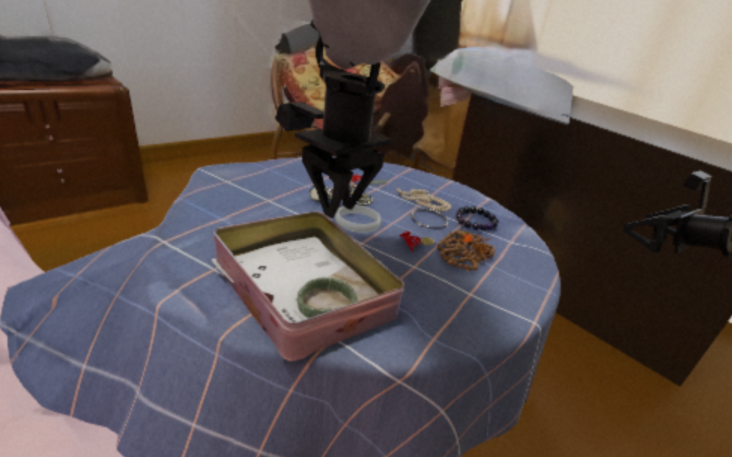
Input: Of the two, the green jade bracelet at x=316, y=284 and the brown wooden prayer beads at x=462, y=236, which one is farther back?
Output: The brown wooden prayer beads
Input: The pink tin box at x=373, y=311: less than 120cm from camera? Yes or no?
Output: Yes
Input: does the camera sit more than 45cm from the surface at x=675, y=220
Yes or no?
Output: Yes
Input: Find the distance between the surface at x=394, y=51 and the camera.
Output: 39.8cm
Input: How far does the surface at x=290, y=354 lie from the point of view of this shot?
Output: 44.0cm
Input: Not the pixel distance, the real one: how far is the surface at x=241, y=292 from the green jade bracelet at x=316, y=284?
Output: 8.6cm
